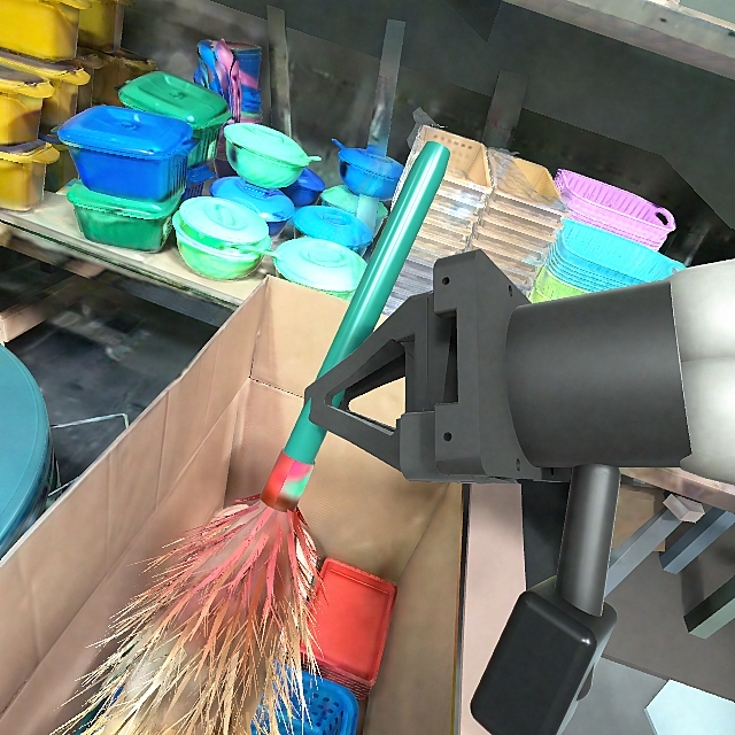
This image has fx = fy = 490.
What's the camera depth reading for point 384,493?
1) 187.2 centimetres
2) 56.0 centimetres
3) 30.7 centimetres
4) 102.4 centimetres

4)

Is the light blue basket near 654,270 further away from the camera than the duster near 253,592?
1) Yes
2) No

1)

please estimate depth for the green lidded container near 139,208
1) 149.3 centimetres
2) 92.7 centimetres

2)

